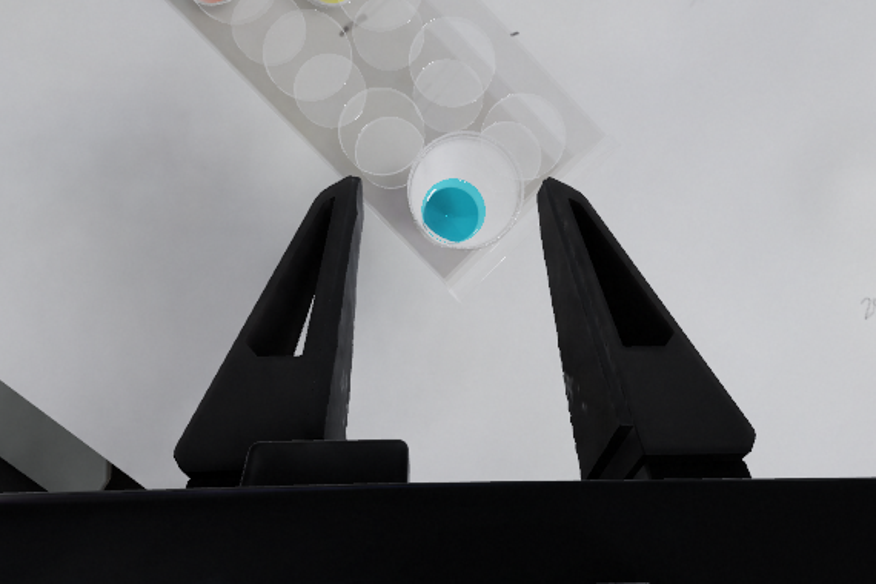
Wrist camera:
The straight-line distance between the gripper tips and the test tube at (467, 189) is 3 in.
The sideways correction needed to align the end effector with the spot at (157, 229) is 6 in left.
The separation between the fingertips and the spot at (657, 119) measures 7 in.
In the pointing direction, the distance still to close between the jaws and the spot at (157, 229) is 4 in.
